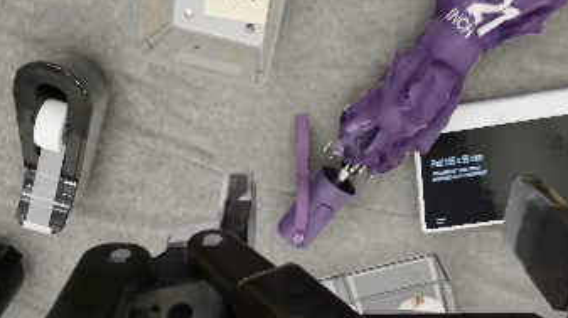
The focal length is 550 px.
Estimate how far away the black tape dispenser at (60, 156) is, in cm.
49.3
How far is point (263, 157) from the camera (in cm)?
52.6
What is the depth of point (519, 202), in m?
0.159
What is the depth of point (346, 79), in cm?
48.3
